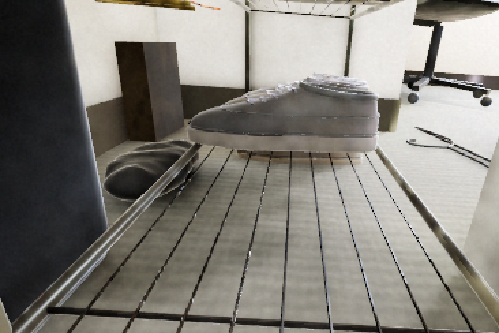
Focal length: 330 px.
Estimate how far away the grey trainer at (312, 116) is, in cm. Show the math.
Physical span ≈ 25.4 cm
Edge pixels: (196, 114), (377, 118)
Span in the image = √((377 − 196)² + (118 − 114)²) = 181 px
Depth = focal length × physical span / span in the image = 330 × 25.4 / 181 = 46.3 cm
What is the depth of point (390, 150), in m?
0.860
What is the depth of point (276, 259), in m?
0.403
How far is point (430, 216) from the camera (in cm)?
32.7
